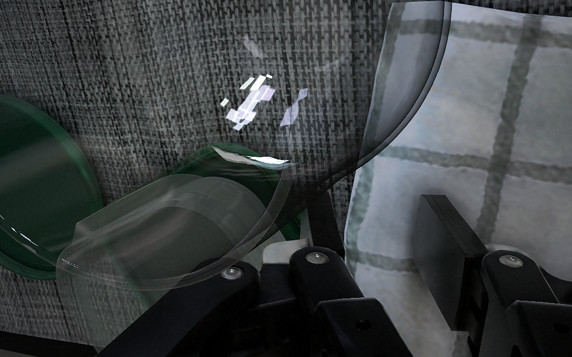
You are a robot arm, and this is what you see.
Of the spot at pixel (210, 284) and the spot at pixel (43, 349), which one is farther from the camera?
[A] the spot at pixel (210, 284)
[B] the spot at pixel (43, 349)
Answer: [B] the spot at pixel (43, 349)
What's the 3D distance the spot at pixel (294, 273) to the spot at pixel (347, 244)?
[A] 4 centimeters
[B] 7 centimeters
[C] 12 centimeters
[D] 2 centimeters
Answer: [B] 7 centimeters
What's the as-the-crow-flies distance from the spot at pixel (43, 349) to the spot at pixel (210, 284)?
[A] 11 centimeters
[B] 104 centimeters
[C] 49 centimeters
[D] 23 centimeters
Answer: [D] 23 centimeters
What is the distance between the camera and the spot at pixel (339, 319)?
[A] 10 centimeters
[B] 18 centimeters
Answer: [A] 10 centimeters
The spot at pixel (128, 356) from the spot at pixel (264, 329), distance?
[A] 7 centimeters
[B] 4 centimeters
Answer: [B] 4 centimeters
